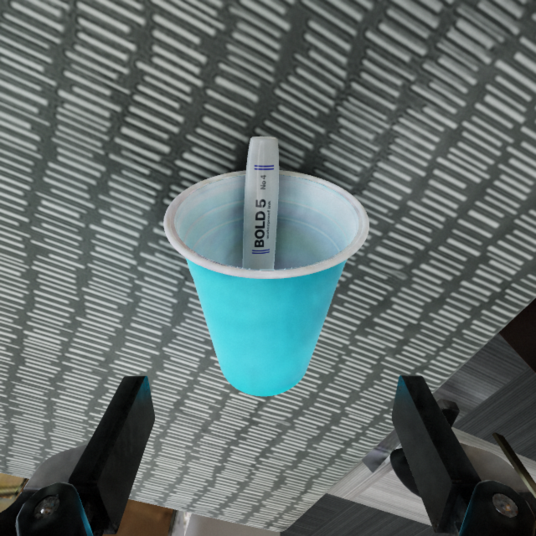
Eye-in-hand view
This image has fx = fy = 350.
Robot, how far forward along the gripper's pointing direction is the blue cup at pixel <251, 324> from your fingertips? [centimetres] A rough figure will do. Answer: 3 centimetres
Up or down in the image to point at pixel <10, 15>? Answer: up
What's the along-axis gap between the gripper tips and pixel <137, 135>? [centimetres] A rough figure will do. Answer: 11 centimetres
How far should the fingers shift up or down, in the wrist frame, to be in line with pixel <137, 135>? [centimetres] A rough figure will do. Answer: 8 centimetres up
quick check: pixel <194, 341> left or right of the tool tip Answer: left
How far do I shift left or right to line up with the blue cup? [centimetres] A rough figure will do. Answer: 1 centimetre left
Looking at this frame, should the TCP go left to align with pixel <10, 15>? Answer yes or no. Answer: yes
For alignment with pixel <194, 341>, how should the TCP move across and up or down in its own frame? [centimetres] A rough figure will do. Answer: 6 centimetres left; 8 centimetres down
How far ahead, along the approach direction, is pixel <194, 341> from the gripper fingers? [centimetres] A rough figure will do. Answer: 12 centimetres
